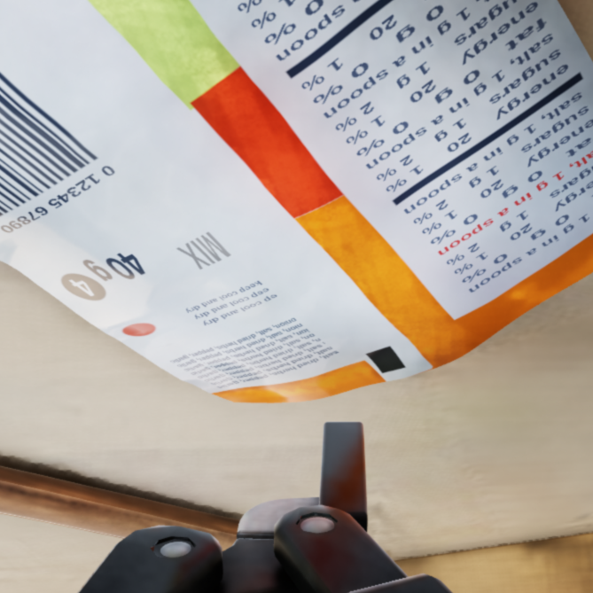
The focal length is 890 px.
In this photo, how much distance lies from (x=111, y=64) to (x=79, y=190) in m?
0.03

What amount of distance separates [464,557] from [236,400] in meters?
0.17

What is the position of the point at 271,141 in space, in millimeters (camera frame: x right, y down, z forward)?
(-4, -27, 159)

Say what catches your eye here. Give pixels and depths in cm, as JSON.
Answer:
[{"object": "wooden spoon", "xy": [69, 504], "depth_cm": 25.5}]

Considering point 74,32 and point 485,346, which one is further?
point 485,346

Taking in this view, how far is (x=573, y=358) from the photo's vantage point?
0.27 meters

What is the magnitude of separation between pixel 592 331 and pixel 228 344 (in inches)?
4.87

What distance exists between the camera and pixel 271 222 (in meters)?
0.17

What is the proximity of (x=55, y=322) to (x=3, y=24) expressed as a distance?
8.6 cm

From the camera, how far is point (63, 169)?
165 millimetres

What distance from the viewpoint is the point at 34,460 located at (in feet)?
0.84

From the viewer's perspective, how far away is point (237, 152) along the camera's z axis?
0.16 meters

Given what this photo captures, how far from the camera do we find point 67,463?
259mm

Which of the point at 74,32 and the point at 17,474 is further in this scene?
the point at 17,474

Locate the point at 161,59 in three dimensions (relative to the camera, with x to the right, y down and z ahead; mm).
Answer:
(-21, -37, 149)

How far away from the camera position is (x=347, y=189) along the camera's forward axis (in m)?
0.17

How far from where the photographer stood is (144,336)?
0.20 m
